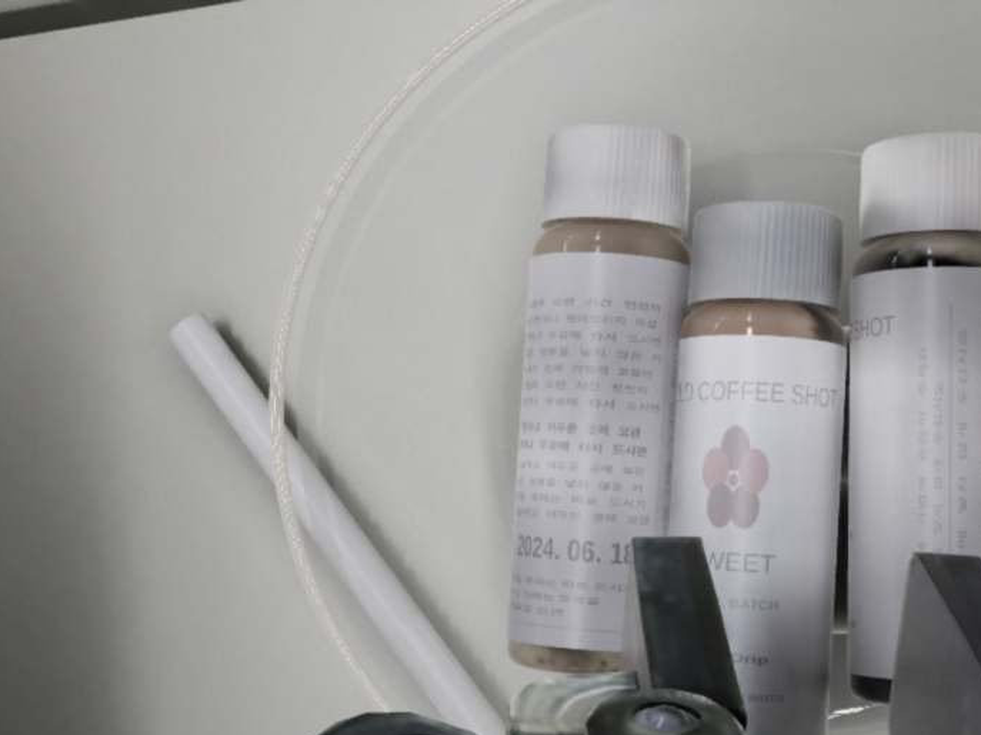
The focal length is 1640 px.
| fingertips to the surface at (x=821, y=504) along approach axis | 0.05 metres. |
| sideways and up-down end effector shift to the small bottle @ (x=617, y=206) | 0.02 metres to the left, 0.03 metres up. |
| distance from camera to the surface at (x=162, y=554) | 0.29 metres. |
| gripper approach offset of the small bottle @ (x=617, y=206) | 0.07 metres. |
| required fingertip move to reach the surface at (x=923, y=424) | 0.02 metres to the right, 0.01 metres up, 0.05 metres forward. |
